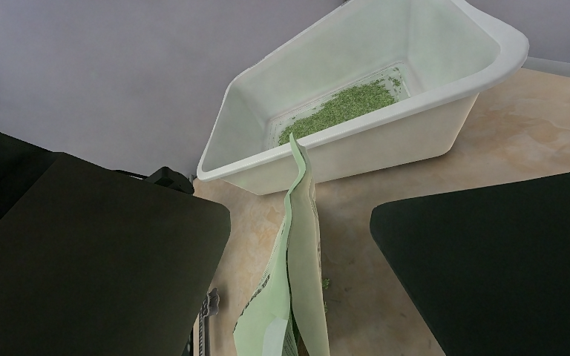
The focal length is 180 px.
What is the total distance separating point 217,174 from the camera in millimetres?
294

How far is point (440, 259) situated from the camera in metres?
0.048

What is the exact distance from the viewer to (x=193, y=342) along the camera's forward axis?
13.74 inches

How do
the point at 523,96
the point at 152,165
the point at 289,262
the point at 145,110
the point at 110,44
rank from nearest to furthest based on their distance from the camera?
the point at 289,262
the point at 523,96
the point at 110,44
the point at 145,110
the point at 152,165

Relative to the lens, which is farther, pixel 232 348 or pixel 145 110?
pixel 145 110

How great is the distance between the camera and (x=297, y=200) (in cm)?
12.4

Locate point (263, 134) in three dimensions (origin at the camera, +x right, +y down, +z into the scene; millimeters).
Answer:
(-62, -128, 532)

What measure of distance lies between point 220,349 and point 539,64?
668mm

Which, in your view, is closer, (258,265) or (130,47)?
(258,265)

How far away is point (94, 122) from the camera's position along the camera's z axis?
1.590 feet

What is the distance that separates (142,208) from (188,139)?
655mm

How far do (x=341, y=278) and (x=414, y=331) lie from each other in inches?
3.59

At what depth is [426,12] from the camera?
0.868ft

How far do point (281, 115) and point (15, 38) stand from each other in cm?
55.9

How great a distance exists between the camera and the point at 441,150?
0.827 ft

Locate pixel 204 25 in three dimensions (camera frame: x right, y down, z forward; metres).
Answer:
(-0.194, -0.368, 0.436)

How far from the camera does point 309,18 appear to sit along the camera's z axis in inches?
19.65
